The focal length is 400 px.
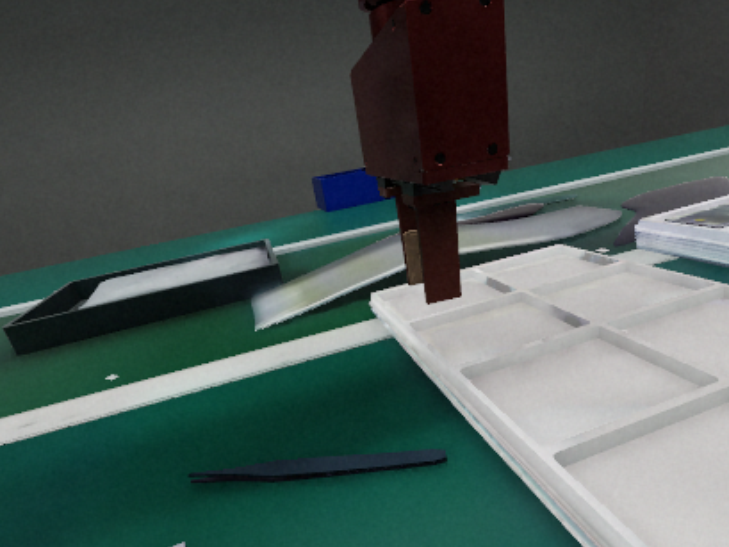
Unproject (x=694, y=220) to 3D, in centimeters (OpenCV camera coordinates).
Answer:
(34.7, -5.6, 42.7)

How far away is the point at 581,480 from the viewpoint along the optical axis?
0.163m

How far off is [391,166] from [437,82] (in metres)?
0.067

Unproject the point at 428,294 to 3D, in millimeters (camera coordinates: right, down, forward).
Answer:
(41, 14, 255)

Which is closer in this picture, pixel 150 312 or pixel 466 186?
pixel 466 186

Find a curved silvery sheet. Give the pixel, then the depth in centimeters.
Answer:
(360, 261), 52.6 centimeters

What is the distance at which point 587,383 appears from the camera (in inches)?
8.70

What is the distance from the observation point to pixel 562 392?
21.7 cm

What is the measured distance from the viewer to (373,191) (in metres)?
1.131

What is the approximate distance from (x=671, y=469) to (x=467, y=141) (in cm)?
16.2

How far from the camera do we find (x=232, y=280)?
51.3 centimetres

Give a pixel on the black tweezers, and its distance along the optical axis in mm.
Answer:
(334,462), 203 mm

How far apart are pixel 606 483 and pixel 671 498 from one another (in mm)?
21

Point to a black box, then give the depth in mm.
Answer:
[57, 325], 466 mm

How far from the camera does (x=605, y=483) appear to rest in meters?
0.160

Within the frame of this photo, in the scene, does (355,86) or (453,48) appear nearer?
(453,48)

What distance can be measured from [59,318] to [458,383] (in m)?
0.479

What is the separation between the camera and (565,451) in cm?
16.9

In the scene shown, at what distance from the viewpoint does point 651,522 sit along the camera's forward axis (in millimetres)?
141

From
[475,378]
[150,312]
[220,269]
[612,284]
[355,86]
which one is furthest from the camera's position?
[220,269]
